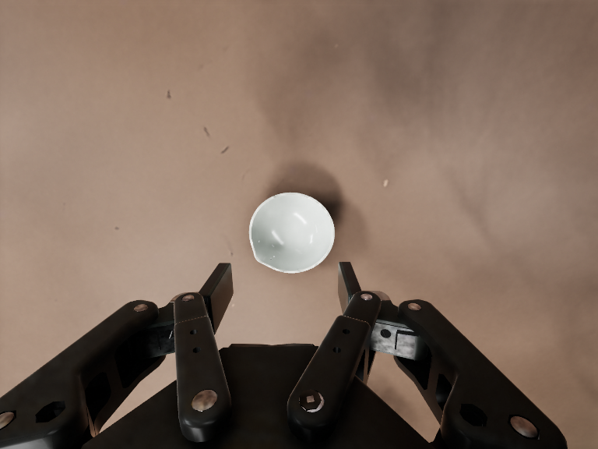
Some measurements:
range offset the surface at (47, 245) behind the surface at (169, 323) (centimeters) = 13
the surface at (174, 128) to the white bowl seen at (289, 239) dist (centimeters) = 13
lens-to-white bowl seen at (289, 239) distance (centimeters) = 23
depth reading for the surface at (174, 128) (centimeters) = 21
distance camera to the surface at (574, 61) (centimeters) = 19
sensor-to-surface at (432, 302) distance (centimeters) = 25
